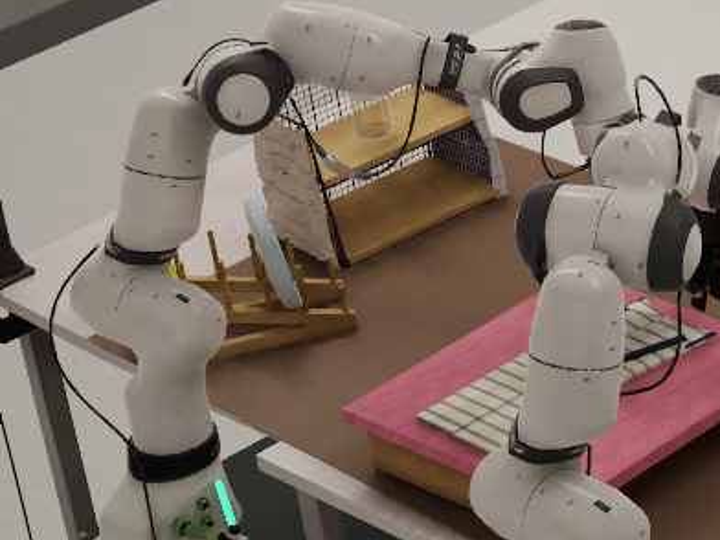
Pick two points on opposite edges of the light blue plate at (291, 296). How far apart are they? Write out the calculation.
True span: about 17.3 cm
Opposite edges: (248, 196), (293, 308)
Span in pixels = sqrt((293 - 248)^2 + (308 - 196)^2) = 121 px
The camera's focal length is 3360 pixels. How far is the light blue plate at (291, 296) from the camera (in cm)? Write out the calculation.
Distance from the camera = focal length * true span / span in pixels = 3360 * 17.3 / 121 = 480.4 cm
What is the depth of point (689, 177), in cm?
399.4
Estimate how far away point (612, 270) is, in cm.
385.4
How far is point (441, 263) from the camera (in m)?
5.03
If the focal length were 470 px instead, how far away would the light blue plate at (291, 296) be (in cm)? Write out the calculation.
Distance from the camera = focal length * true span / span in pixels = 470 * 17.3 / 121 = 67.2 cm
